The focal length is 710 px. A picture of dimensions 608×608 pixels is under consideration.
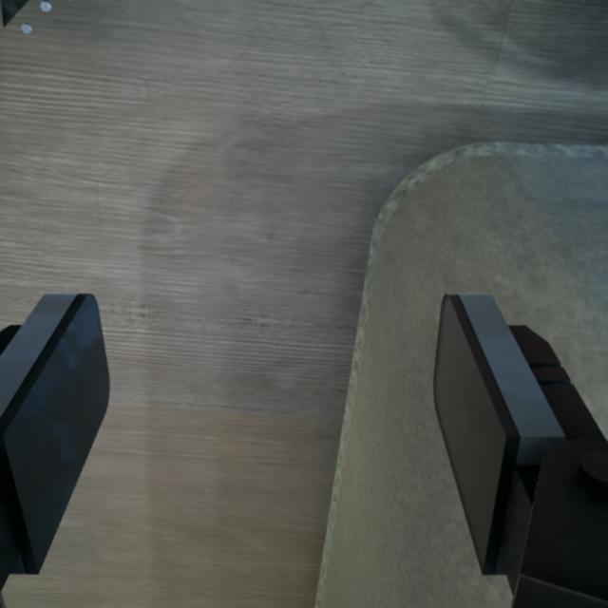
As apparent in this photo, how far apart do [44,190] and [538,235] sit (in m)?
0.386

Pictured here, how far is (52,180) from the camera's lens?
544mm

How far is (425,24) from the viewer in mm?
490

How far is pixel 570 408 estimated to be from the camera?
0.295ft

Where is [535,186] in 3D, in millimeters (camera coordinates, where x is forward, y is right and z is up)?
(365, 119, 60)

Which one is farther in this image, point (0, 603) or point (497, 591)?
point (497, 591)

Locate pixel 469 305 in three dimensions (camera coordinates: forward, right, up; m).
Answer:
(0.105, 0.024, 0.000)

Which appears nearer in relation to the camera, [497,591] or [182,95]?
[497,591]

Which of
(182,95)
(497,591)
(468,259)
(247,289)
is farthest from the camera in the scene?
(247,289)

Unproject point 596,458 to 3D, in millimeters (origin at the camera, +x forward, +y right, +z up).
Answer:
(72, 30, -16)

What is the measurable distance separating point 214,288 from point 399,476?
286 millimetres

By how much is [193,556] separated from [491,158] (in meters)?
0.554

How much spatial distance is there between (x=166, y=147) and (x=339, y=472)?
278mm

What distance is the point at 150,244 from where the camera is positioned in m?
0.573

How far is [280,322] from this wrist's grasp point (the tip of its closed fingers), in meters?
0.500

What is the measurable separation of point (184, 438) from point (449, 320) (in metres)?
0.602

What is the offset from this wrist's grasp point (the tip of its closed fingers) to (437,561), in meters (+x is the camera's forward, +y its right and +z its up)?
(0.210, 0.066, -0.110)

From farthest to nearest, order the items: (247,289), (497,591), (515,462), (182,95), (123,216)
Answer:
(247,289) > (123,216) > (182,95) > (497,591) > (515,462)

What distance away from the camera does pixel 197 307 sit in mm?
604

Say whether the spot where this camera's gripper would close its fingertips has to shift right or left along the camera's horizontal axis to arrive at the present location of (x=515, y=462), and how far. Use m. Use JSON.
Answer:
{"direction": "right", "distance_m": 0.029}

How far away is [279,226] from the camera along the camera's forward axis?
56.7 centimetres

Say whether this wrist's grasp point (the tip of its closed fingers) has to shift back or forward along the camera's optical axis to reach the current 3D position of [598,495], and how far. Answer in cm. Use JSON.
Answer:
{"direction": "back", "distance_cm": 4.4}

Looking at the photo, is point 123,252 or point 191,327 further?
point 191,327

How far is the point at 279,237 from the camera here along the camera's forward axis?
1.876ft

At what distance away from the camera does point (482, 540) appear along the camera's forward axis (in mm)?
89

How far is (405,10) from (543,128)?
137 mm

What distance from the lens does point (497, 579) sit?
292 millimetres
